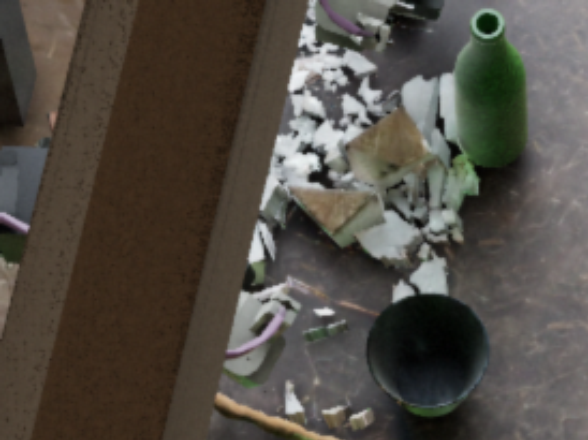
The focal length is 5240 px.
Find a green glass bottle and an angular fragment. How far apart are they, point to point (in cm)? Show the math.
Green glass bottle: at (490, 63), depth ≈ 402.1 cm
Angular fragment: at (389, 162), depth ≈ 416.0 cm
Difference in the image plane ≈ 11.1 cm
Depth difference = 416.0 - 402.1 = 13.9 cm
Distance = sqrt(difference in the image plane^2 + depth difference^2) = sqrt(11.1^2 + 13.9^2) = 17.8 cm
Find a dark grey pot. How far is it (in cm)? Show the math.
Location: (410, 346)
Edges: (386, 309), (469, 392)
Apparent size = sqrt((469 - 386)^2 + (392 - 309)^2) = 117 px
Real size ≈ 9.5 cm
Distance from the camera = focal length * real size / apparent size = 5240 * 9.5 / 117 = 425.5 cm
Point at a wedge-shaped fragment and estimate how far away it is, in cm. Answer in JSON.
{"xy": [318, 204], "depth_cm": 414.1}
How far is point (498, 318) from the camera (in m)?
4.150
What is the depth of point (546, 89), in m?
4.214
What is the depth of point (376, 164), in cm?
415.8
